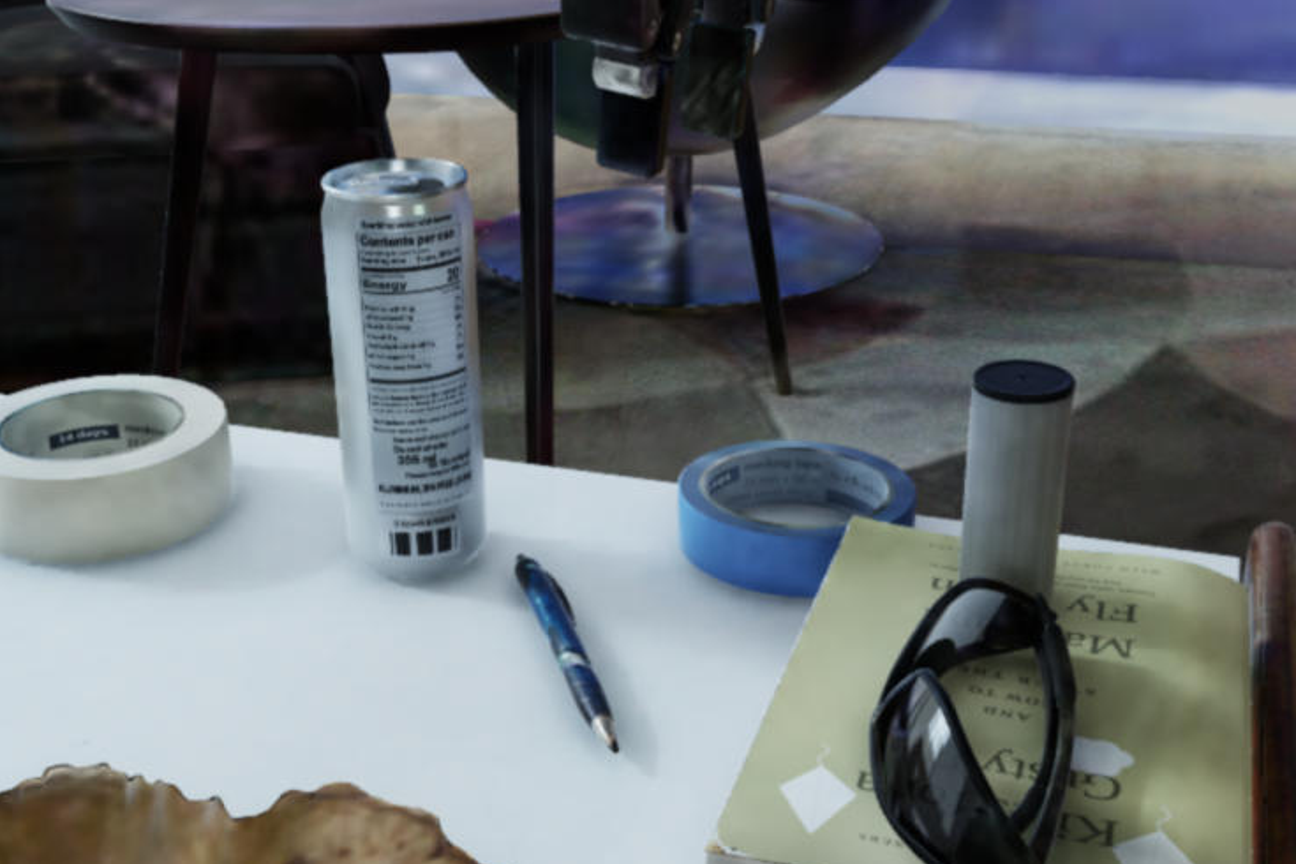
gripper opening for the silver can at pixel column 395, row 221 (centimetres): 5.5
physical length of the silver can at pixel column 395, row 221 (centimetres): 16.2
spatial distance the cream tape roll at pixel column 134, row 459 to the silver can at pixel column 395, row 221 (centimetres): 16.5
